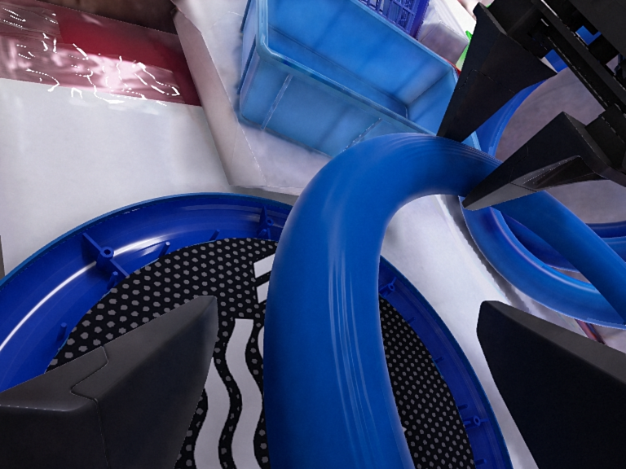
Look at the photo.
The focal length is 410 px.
How far ahead of the fingertips, along the approach axis, is point x=369, y=173? -> Approximately 6.0 cm.
How far left or right should I steer the arm to line up with point x=369, y=173? -> 1.2 cm to the right.
Measured only along the gripper's pointing direction, how far away from the fingertips is point x=206, y=17? -> Approximately 27.5 cm.
How far should the hand move laterally to line up with point x=250, y=443? -> 3.7 cm to the left.
does the gripper need to shift right to line up with point x=206, y=17
Answer yes or no. -> No.
depth from camera for point x=250, y=443 -> Approximately 18.4 cm.
